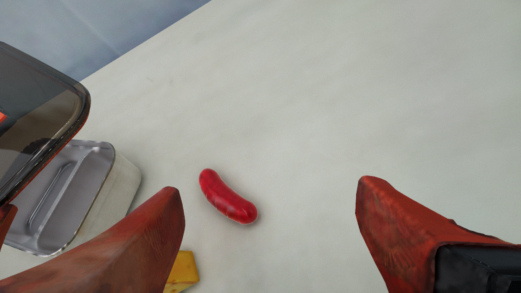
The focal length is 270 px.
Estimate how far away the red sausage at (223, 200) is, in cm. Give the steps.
True size ≈ 2.8 cm
Edges: (216, 209), (233, 190)
Size in pixels = √((233 − 216)² + (209 − 190)²) = 25 px
Distance = focal length × true size ÷ size in pixels = 270 × 2.8 ÷ 25 = 30.2 cm
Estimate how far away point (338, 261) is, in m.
0.255
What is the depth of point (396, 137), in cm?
29.4
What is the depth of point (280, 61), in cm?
41.8
